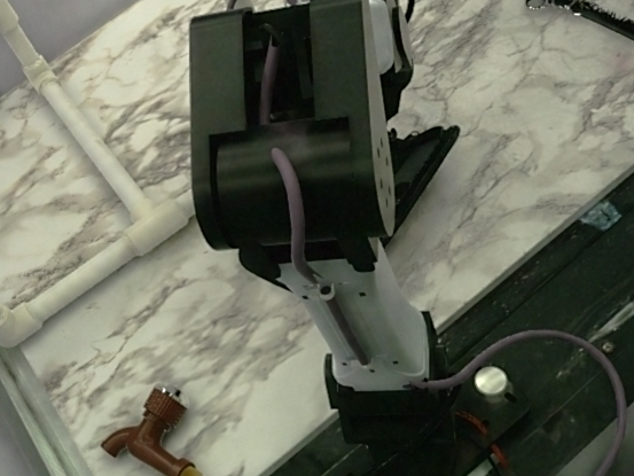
- Guess how far the brown faucet at (166, 408) is from the lens. I need it in cm.
= 78.7
- Give an estimate of the distance between the point at (582, 408) and the brown faucet at (166, 408). I need it in cm.
= 35.3
- Quick one: depth of the point at (386, 92) in cm?
= 69.2
